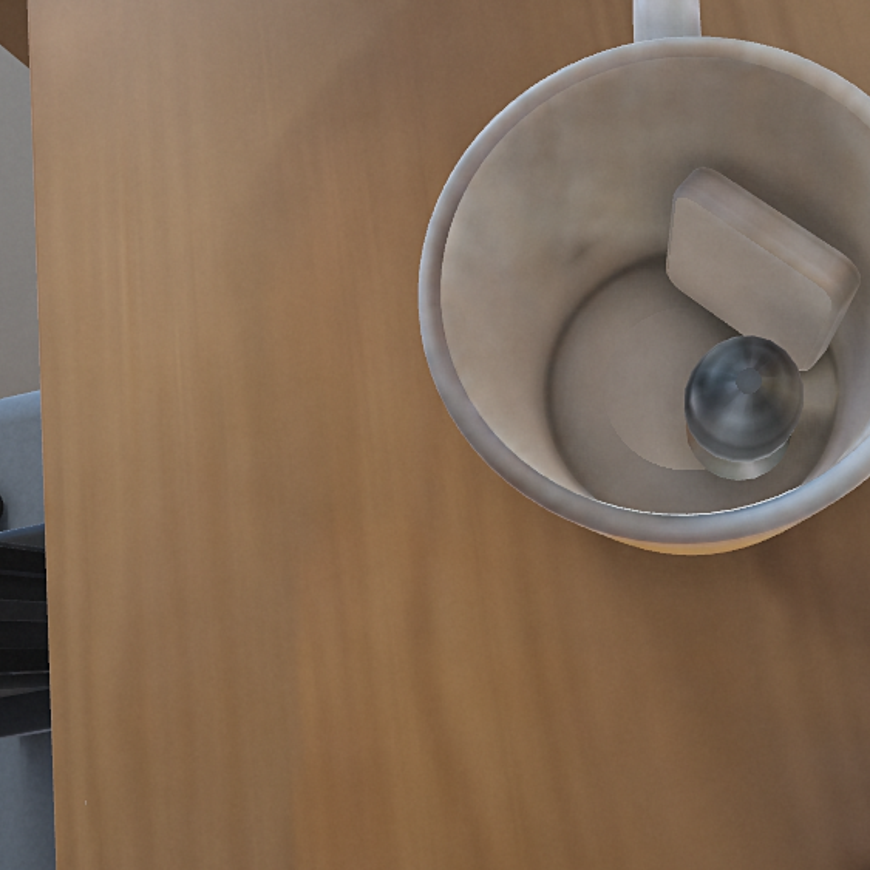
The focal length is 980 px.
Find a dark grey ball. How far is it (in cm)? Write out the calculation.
Pixel: (747, 407)
Opposite edges: (684, 407), (803, 407)
Size in the image = 803 - 684 = 119 px
Actual size: about 2.4 cm
Distance from the camera = focal length * actual size / size in the image = 980 * 2.4 / 119 = 19.8 cm
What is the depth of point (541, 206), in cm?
19.8
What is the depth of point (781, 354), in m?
0.196
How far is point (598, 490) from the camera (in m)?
0.229
